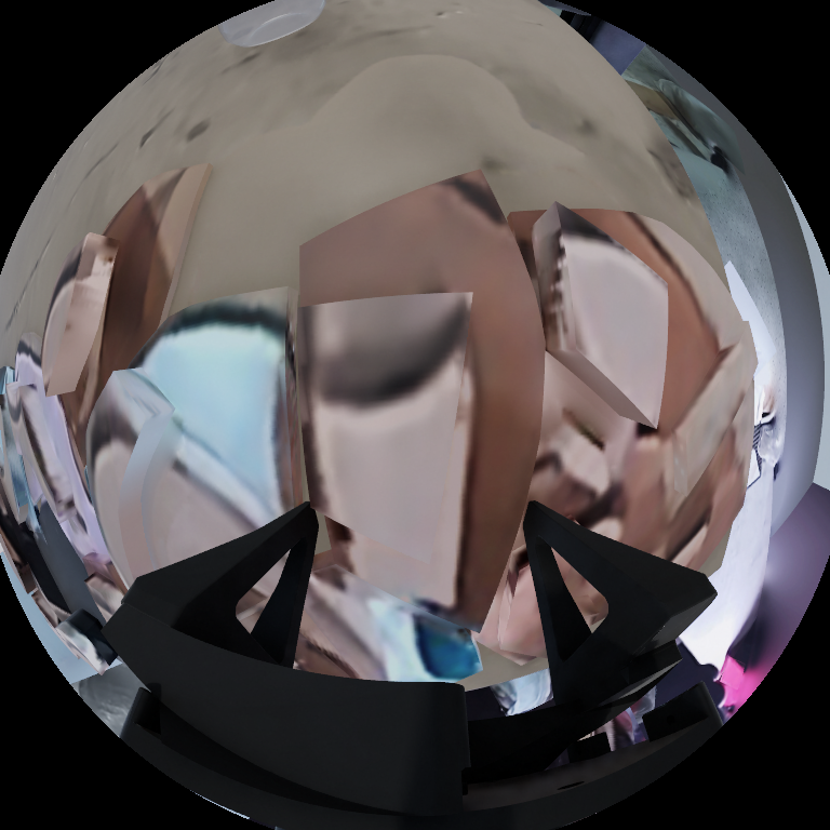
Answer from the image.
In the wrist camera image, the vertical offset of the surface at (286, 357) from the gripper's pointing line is 60 mm up.
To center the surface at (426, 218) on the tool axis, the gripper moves 1 mm right and 106 mm up.
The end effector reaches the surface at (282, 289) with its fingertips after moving 51 mm left, 85 mm up and 18 mm forward.
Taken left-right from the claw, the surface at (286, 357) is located 50 mm left.
